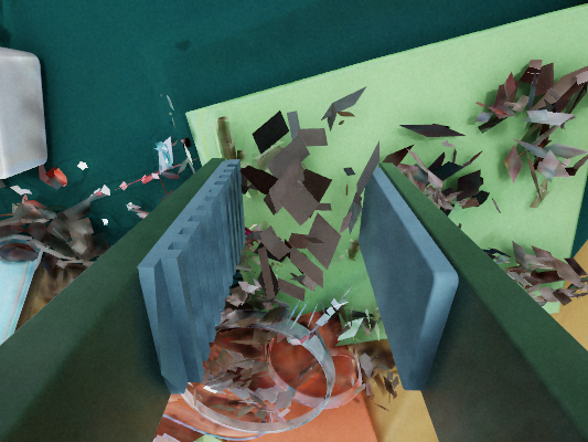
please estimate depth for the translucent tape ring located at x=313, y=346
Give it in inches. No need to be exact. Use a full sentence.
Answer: The translucent tape ring located at x=313, y=346 appears at a camera distance of 6 inches.
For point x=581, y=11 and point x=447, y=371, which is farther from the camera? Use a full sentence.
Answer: Of point x=581, y=11 and point x=447, y=371, the one sitting further away is point x=581, y=11.
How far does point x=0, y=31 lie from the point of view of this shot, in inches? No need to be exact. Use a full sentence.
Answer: The camera sees point x=0, y=31 at a depth of 4 inches.
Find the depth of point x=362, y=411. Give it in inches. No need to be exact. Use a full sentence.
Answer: From where the picture was taken, point x=362, y=411 is about 7 inches away.
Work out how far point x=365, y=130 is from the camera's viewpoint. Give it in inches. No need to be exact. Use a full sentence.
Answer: From where the picture was taken, point x=365, y=130 is about 4 inches away.
